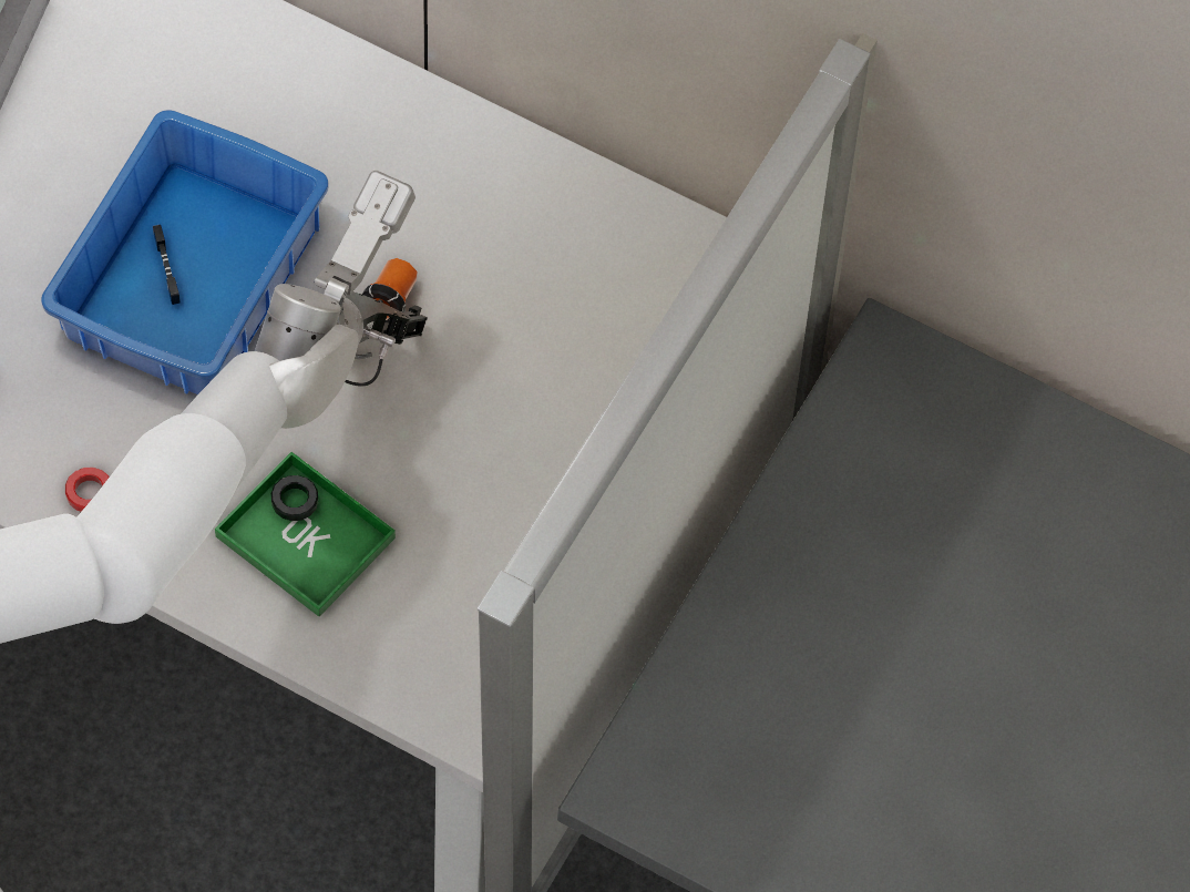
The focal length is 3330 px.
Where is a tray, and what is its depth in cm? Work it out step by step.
Location: (346, 539)
Endpoints: (251, 491), (358, 574)
Span in the image = sqrt((358 - 251)**2 + (574 - 491)**2) = 135 px
Real span ~ 12.8 cm
Depth = focal length * real span / span in the image = 3330 * 12.8 / 135 = 315.7 cm
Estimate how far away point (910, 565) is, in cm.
299.7
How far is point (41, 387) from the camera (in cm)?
303.9
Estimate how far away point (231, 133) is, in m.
3.088
